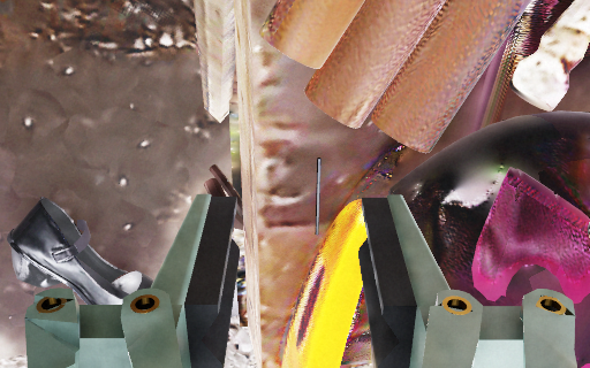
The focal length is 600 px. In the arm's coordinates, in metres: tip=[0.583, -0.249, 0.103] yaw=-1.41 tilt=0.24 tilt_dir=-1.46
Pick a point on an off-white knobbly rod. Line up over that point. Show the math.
Off-white knobbly rod: at (545, 79)
Going straight down, the gripper lands at: (263, 149)
Gap right in the image ≈ 0.103 m
Gap up in the image ≈ 0.027 m
Image right, in the arm's axes = (cos(yaw), sin(yaw)) = (cos(-1.41), sin(-1.41)) = (0.160, -0.987)
Image up, in the arm's axes = (-sin(yaw), cos(yaw)) = (0.987, 0.160)
Move = gap right × image right + gap up × image up = 0.103 × (0.160, -0.987) + 0.027 × (0.987, 0.160) = (0.043, -0.097) m
Target = tip + move = (0.583, -0.249) + (0.043, -0.097) = (0.626, -0.346) m
Distance to move = √(0.043² + (-0.097)²) = 0.106 m
Lined up before the move (within 0.02 m)? 0.106 ≥ 0.02, so no
